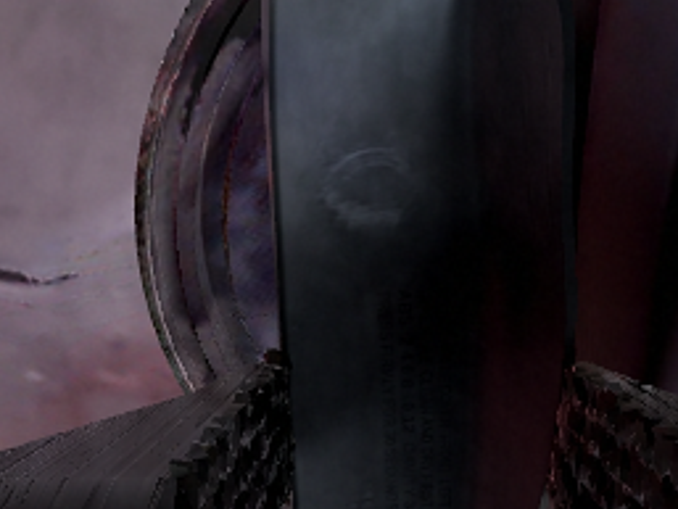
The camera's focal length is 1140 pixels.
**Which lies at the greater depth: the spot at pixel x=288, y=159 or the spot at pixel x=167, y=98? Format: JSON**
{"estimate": "spot at pixel x=167, y=98"}

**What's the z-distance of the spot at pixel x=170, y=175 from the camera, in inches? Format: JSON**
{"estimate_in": 7.7}

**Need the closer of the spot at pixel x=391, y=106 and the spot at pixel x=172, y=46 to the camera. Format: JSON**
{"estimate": "spot at pixel x=391, y=106"}

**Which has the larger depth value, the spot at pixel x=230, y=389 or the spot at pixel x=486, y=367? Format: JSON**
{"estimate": "spot at pixel x=486, y=367"}

